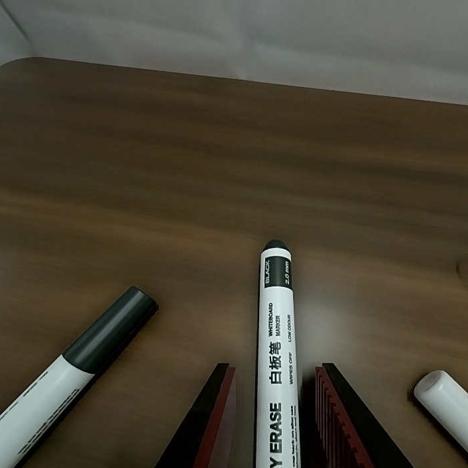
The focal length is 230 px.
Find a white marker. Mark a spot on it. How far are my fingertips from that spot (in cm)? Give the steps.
Where the fingertips would meet: at (275, 395), depth ≈ 9.2 cm
White marker: at (277, 411), depth ≈ 8.7 cm
Ahead = object depth − fingertip depth = 8.7 − 9.2 = -0.5 cm
Right of the fingertips ≈ 0.0 cm
Down from the fingertips ≈ 0.3 cm
Total distance = √(ahead² + right² + down²) = √((-0.5)² + 0.0² + 0.3²) = 0.6 cm
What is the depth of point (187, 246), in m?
0.144
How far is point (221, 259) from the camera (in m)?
0.140
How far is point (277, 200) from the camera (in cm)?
16.4
